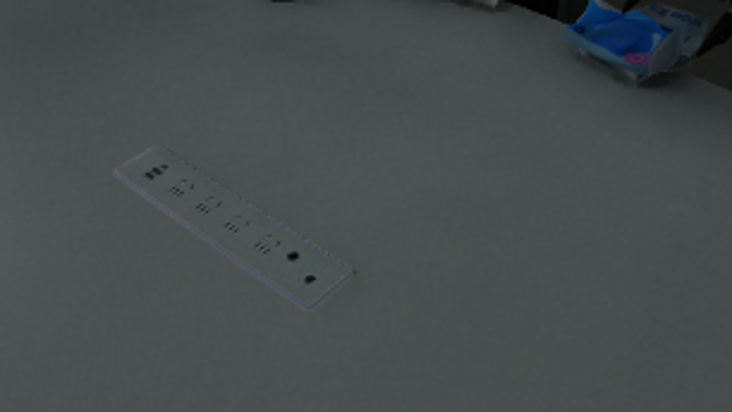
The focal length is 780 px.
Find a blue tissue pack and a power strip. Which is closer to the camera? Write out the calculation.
Blue tissue pack: pixel (639, 37), depth ≈ 95.0 cm
Power strip: pixel (168, 173), depth ≈ 80.2 cm
Comparison: 80.2 < 95.0
Closer to the camera: power strip
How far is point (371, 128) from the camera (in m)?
0.878
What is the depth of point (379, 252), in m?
0.724
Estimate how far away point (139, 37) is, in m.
1.037
